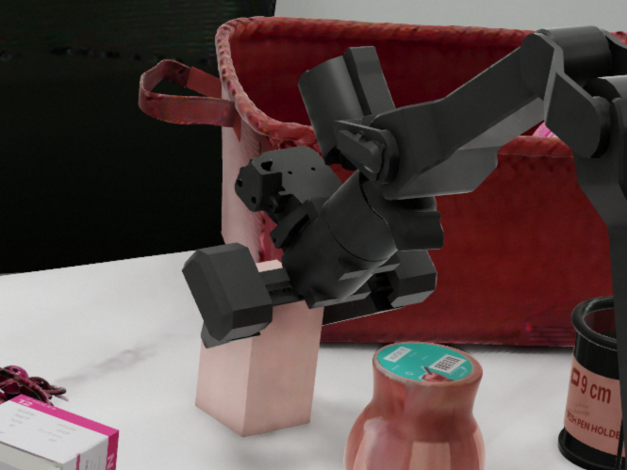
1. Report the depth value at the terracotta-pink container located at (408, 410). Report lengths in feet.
7.8 feet
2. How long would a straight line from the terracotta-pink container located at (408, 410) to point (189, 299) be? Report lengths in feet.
1.3 feet
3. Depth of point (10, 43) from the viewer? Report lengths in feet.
10.8 feet
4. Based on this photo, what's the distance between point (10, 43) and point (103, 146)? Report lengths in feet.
0.5 feet
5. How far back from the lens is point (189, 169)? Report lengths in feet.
11.2 feet
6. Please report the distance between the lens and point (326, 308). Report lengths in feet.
8.2 feet
